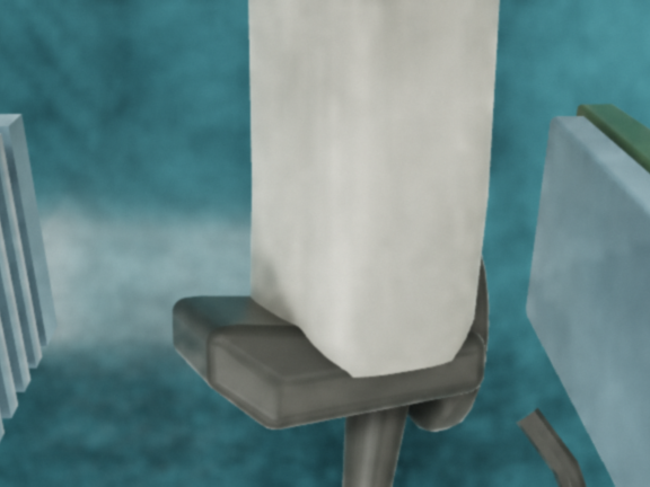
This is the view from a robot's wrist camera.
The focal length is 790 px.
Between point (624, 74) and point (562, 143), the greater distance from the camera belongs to point (624, 74).
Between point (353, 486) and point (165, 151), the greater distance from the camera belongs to point (165, 151).
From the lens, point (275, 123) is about 0.096 meters away.
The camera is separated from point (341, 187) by 0.090 meters.
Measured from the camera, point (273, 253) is 0.100 meters away.
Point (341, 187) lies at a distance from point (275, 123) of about 0.013 meters.
